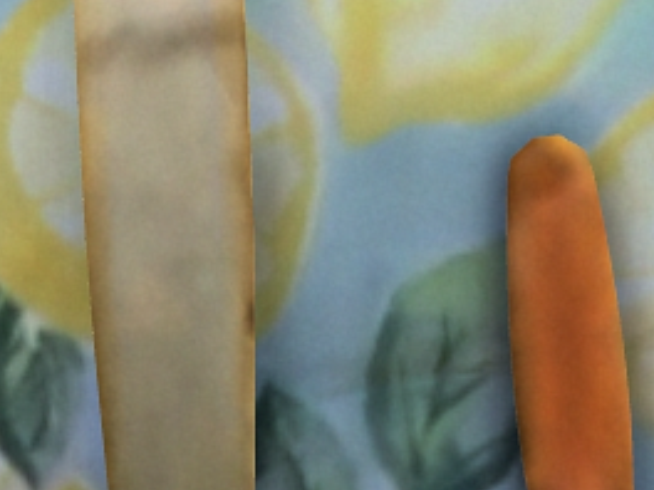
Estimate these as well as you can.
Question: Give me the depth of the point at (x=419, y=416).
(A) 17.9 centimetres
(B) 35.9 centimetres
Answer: (A)

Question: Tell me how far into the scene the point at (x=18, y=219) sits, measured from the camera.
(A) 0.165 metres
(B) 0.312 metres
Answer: (A)

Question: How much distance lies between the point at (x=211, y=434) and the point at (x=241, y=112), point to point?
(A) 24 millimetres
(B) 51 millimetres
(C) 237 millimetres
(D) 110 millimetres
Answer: (B)

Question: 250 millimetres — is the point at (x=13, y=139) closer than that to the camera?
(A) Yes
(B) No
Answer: (A)

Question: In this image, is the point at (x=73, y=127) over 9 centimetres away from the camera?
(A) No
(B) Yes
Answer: (B)

